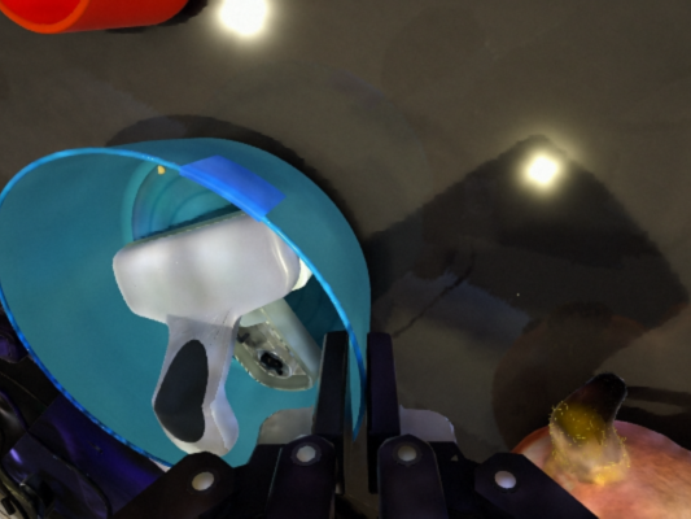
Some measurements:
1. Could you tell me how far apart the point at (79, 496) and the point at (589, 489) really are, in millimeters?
509 millimetres
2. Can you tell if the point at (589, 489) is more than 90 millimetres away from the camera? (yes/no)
yes
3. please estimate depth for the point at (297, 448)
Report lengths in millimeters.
103 millimetres
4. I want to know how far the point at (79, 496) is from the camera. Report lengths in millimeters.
503 millimetres
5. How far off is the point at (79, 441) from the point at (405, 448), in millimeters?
443 millimetres
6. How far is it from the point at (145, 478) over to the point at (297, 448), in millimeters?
410 millimetres
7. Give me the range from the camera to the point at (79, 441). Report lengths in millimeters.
452 millimetres
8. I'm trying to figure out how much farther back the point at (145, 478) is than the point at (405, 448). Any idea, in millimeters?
347 millimetres
